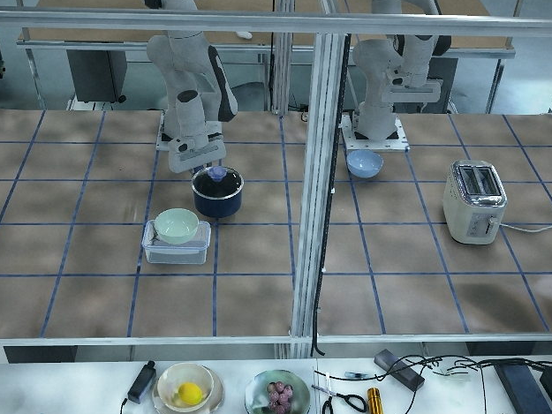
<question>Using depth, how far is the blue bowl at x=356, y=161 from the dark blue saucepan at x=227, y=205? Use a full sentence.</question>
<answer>Taking depth into account, the blue bowl at x=356, y=161 and the dark blue saucepan at x=227, y=205 are 0.60 meters apart.</answer>
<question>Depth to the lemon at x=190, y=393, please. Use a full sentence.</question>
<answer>Relative to the camera, the lemon at x=190, y=393 sits at a depth of 1.76 meters.</answer>
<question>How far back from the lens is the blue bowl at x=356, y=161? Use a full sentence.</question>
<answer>The camera is separated from the blue bowl at x=356, y=161 by 2.53 meters.</answer>
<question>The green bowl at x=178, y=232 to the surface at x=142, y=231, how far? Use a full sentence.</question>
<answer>The distance separating the green bowl at x=178, y=232 and the surface at x=142, y=231 is roughly 0.18 meters.</answer>
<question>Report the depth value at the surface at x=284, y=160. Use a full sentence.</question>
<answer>The camera sees the surface at x=284, y=160 at a depth of 2.55 meters.</answer>
